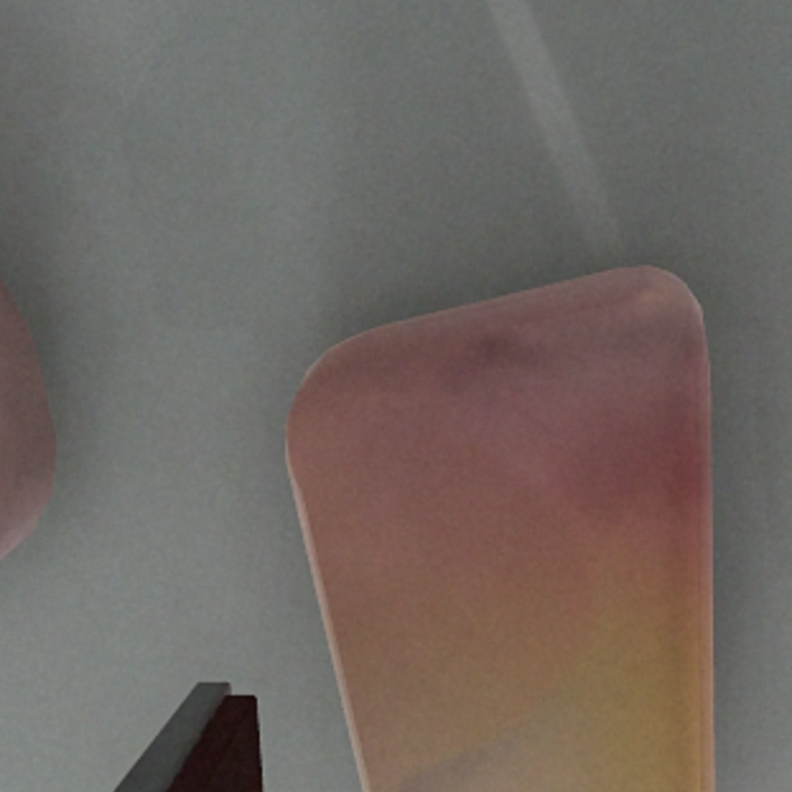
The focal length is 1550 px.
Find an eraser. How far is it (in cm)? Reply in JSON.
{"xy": [574, 665], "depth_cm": 16.7}
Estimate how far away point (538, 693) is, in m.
0.168
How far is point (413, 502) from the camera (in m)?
0.160
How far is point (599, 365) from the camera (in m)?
0.153
